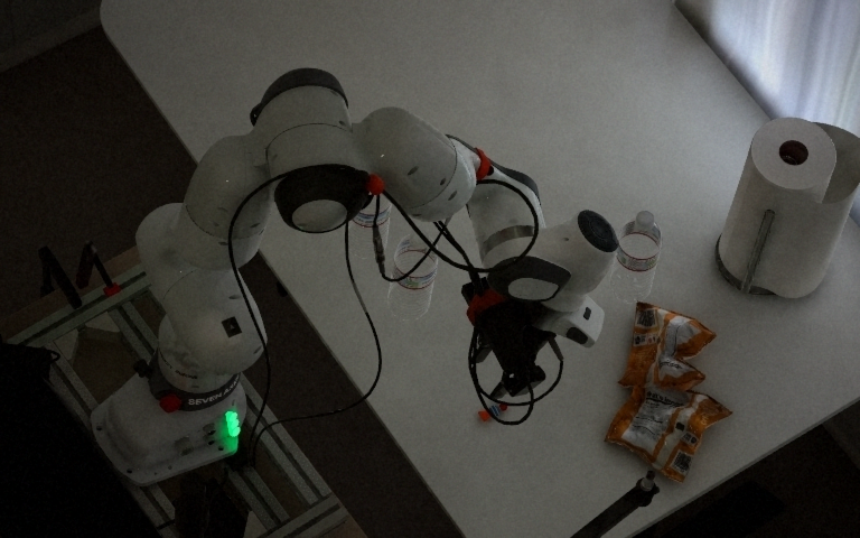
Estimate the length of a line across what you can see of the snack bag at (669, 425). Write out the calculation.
Physical span ~ 12.5 cm
Edge pixels: (627, 401), (700, 443)
Span in pixels = sqrt((700 - 627)**2 + (443 - 401)**2) = 84 px
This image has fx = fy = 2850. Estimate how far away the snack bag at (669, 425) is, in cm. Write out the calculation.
Depth = focal length * physical span / span in pixels = 2850 * 12.5 / 84 = 424.1 cm
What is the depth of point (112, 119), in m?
5.198
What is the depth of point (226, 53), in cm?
438.8
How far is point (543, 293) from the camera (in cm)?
380.3
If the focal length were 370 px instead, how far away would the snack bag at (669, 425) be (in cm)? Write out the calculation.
Depth = focal length * physical span / span in pixels = 370 * 12.5 / 84 = 55.1 cm
